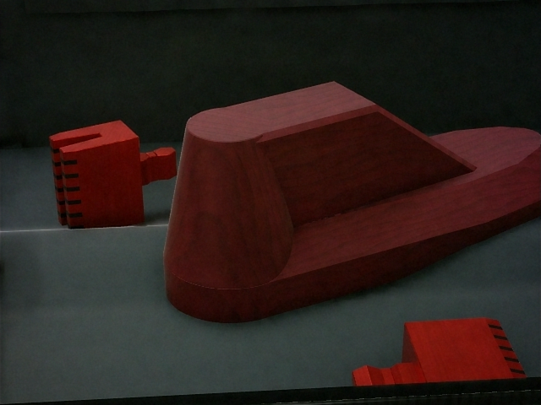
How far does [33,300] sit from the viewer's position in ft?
1.31

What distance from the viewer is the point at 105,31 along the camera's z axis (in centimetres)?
48.5

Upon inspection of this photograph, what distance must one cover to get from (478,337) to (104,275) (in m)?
0.15

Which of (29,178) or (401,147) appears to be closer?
(401,147)

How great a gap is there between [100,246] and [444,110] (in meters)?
0.19

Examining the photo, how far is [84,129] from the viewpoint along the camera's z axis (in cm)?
43.9

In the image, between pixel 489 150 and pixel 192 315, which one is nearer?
pixel 192 315

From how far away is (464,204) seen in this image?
0.42 meters

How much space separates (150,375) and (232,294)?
0.139 ft

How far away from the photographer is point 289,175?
37.8 centimetres

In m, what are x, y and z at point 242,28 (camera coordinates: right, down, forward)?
(-0.013, -0.081, 0.489)

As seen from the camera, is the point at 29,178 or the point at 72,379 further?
the point at 29,178

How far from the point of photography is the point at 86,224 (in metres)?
0.44

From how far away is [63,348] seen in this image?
1.215 feet

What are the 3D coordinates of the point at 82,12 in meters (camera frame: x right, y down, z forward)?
(-0.085, -0.086, 0.479)

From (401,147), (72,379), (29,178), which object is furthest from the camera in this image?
(29,178)

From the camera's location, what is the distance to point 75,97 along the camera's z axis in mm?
497

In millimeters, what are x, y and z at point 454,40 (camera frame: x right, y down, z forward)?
(87, -77, 499)

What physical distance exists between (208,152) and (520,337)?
0.13 m

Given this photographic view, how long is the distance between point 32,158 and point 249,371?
7.71 inches

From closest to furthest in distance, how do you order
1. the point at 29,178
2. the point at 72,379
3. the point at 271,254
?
the point at 72,379 < the point at 271,254 < the point at 29,178

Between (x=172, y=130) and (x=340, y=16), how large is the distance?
9.6 cm

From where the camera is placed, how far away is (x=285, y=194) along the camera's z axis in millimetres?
381
